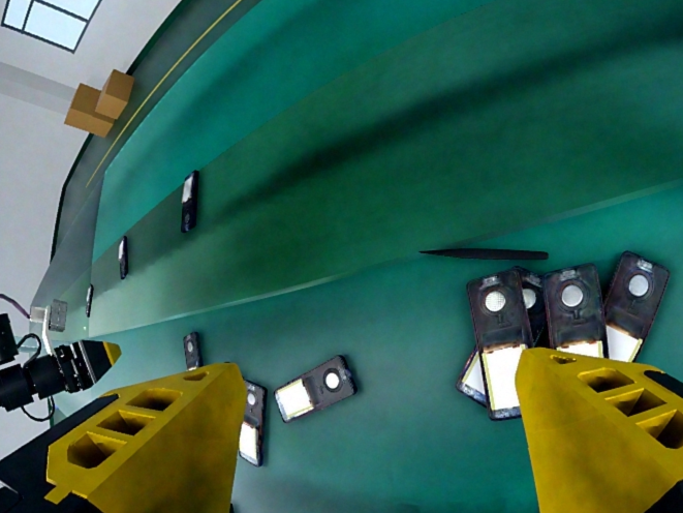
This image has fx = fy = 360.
- range to the thin black rod seen at (538,255): 266 mm
- range to the surface at (493,367): 253 mm
- range to the surface at (154,121): 922 mm
- range to the surface at (380,355): 348 mm
- range to the surface at (503,81): 306 mm
- range to the surface at (494,505): 247 mm
- real distance the thin black rod seen at (538,255) to the surface at (493,367): 100 mm
